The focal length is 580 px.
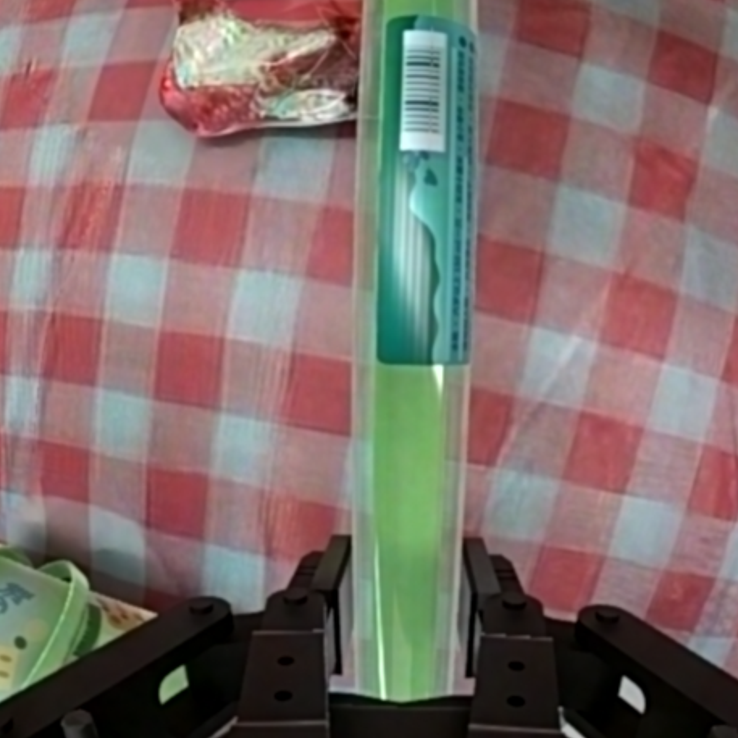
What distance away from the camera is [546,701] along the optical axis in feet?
0.215

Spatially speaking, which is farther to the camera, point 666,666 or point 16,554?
point 16,554

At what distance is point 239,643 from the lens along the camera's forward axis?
100 millimetres

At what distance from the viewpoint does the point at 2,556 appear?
8.76 inches

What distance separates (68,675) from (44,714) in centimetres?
1.1

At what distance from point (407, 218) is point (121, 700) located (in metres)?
0.104

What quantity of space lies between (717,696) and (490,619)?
45 mm

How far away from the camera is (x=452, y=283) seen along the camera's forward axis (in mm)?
121

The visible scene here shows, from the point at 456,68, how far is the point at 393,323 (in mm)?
59

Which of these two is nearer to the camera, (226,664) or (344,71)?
(226,664)

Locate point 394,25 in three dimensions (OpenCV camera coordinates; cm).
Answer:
(0.4, -7.8, 11.5)

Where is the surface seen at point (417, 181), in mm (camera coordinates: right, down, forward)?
(9, -39, 117)

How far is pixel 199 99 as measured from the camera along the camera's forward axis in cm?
20.9

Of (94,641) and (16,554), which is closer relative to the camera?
(94,641)

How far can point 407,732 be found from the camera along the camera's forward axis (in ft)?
0.224

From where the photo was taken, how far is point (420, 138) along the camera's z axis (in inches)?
4.58

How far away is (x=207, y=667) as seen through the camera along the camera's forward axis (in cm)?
9.8
